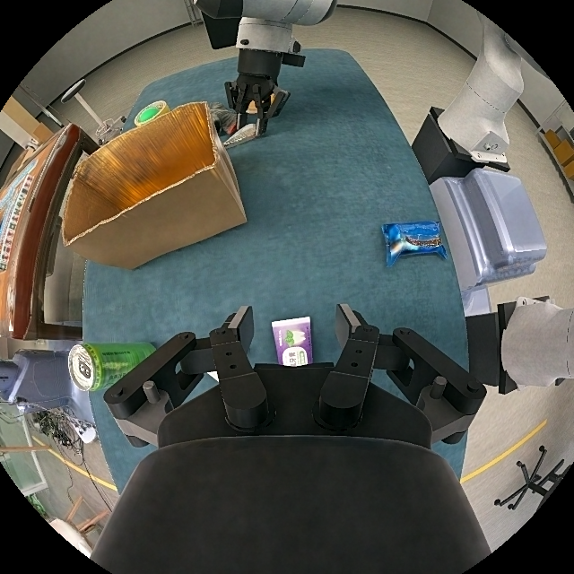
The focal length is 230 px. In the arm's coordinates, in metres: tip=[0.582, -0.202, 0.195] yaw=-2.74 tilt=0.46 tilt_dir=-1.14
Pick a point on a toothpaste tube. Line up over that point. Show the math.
Toothpaste tube: pixel (291, 347)
Where the gripper would land: (296, 325)
Gap right in the image ≈ -0.007 m
Gap up in the image ≈ -0.030 m
Image right, in the arm's axes = (cos(yaw), sin(yaw)) = (cos(-2.74), sin(-2.74)) = (-0.920, -0.391)
Image up, in the arm's axes = (-sin(yaw), cos(yaw)) = (0.391, -0.920)
Move = gap right × image right + gap up × image up = -0.007 × (-0.920, -0.391) + (-0.030) × (0.391, -0.920) = (-0.005, 0.030) m
Goal = tip + move = (0.582, -0.202) + (-0.005, 0.030) = (0.577, -0.172) m
Distance to move = √((-0.005)² + 0.030²) = 0.030 m
Already lined up (within 0.02 m)? 0.030 ≥ 0.02, so no
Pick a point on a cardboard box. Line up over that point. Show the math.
Cardboard box: pixel (191, 178)
Where the gripper would land: (296, 325)
Gap right in the image ≈ -0.098 m
Gap up in the image ≈ 0.137 m
Image right, in the arm's axes = (cos(yaw), sin(yaw)) = (cos(-2.74), sin(-2.74)) = (-0.920, -0.391)
Image up, in the arm's axes = (-sin(yaw), cos(yaw)) = (0.391, -0.920)
Move = gap right × image right + gap up × image up = -0.098 × (-0.920, -0.391) + 0.137 × (0.391, -0.920) = (0.144, -0.088) m
Goal = tip + move = (0.582, -0.202) + (0.144, -0.088) = (0.726, -0.290) m
Distance to move = √(0.144² + (-0.088)²) = 0.169 m
Already lined up (within 0.02 m)? 0.169 ≥ 0.02, so no
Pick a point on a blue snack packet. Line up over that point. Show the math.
Blue snack packet: pixel (397, 237)
Where the gripper would land: (296, 325)
Gap right in the image ≈ 0.147 m
Gap up in the image ≈ 0.115 m
Image right, in the arm's axes = (cos(yaw), sin(yaw)) = (cos(-2.74), sin(-2.74)) = (-0.920, -0.391)
Image up, in the arm's axes = (-sin(yaw), cos(yaw)) = (0.391, -0.920)
Move = gap right × image right + gap up × image up = 0.147 × (-0.920, -0.391) + 0.115 × (0.391, -0.920) = (-0.090, -0.163) m
Goal = tip + move = (0.582, -0.202) + (-0.090, -0.163) = (0.492, -0.365) m
Distance to move = √((-0.090)² + (-0.163)²) = 0.186 m
Already lined up (within 0.02 m)? 0.186 ≥ 0.02, so no
